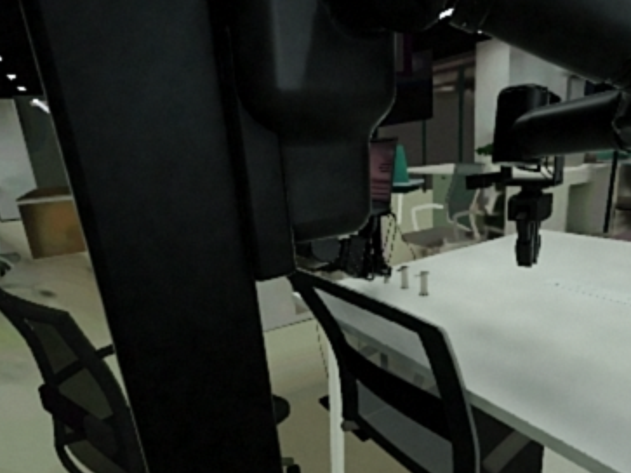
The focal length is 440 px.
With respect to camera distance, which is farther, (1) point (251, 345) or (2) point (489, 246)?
(2) point (489, 246)

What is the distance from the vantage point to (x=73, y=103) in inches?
18.22

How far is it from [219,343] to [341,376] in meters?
0.596

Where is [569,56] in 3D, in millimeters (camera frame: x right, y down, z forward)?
(244, -170, 425)

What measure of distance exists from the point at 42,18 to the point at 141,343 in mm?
332

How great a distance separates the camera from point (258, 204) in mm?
542

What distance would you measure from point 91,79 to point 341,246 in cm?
70.6

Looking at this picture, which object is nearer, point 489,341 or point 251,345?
point 251,345

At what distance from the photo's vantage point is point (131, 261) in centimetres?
50.3

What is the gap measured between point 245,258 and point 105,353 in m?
1.002

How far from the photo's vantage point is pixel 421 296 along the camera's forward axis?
1.175 meters

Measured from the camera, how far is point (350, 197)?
0.606 m

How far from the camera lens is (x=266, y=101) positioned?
0.504 meters

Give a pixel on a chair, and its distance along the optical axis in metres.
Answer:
(447,451), 0.843 metres

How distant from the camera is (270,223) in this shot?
1.813 ft

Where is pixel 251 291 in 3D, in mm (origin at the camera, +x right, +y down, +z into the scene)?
(-82, 74, 575)

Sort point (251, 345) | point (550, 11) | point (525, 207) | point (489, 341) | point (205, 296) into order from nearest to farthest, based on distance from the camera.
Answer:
point (550, 11) → point (205, 296) → point (251, 345) → point (525, 207) → point (489, 341)

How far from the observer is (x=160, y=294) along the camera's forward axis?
521 mm
